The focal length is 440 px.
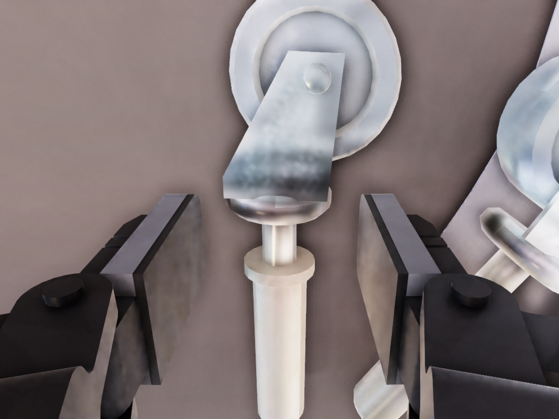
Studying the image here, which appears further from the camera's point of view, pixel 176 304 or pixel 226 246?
pixel 226 246

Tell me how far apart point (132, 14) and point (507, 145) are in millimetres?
96

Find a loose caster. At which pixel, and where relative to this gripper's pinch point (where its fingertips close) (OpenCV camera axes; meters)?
(336,76), offset (0.012, -0.036, -0.007)

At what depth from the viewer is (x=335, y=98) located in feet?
0.309

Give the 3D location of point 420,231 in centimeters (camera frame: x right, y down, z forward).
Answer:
(2.9, 0.5, 8.7)

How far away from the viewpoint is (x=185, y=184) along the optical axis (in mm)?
123

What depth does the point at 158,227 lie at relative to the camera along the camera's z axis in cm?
8.2

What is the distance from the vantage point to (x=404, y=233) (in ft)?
0.256

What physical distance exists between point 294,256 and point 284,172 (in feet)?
0.086

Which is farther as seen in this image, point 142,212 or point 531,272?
point 142,212

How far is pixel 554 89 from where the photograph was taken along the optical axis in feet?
0.292

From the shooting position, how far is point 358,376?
14.4 cm

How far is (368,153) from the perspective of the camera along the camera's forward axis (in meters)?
0.120

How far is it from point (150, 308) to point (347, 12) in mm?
70

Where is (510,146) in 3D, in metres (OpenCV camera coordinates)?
(0.053, -0.015, 0.099)

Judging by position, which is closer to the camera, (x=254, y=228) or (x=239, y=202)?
(x=239, y=202)

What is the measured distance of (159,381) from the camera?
0.075 meters

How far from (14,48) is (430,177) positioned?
113 millimetres
